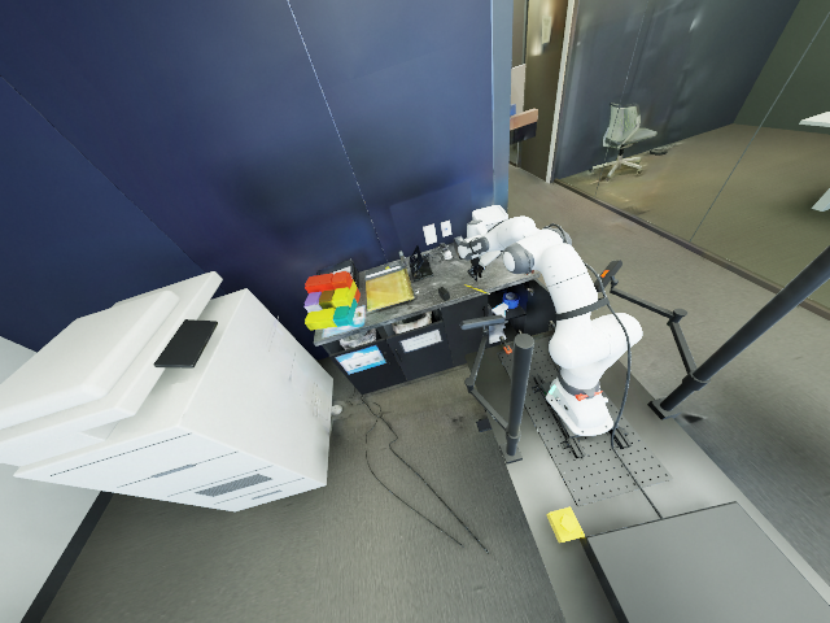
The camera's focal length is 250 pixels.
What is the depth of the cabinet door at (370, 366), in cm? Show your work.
Real span ≈ 39.4 cm
Edges: (344, 375), (395, 359)
Apparent span = √((395 − 344)² + (375 − 359)²) = 53 px
Depth = focal length × real span / apparent span = 250 × 39.4 / 53 = 185.8 cm
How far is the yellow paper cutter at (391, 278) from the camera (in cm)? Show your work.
Real span ≈ 30.8 cm
Edges: (365, 287), (408, 274)
Apparent span = √((408 − 365)² + (287 − 274)²) = 45 px
Depth = focal length × real span / apparent span = 250 × 30.8 / 45 = 171.1 cm
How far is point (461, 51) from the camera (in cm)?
122.3
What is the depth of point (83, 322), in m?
1.135
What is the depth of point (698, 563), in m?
0.595
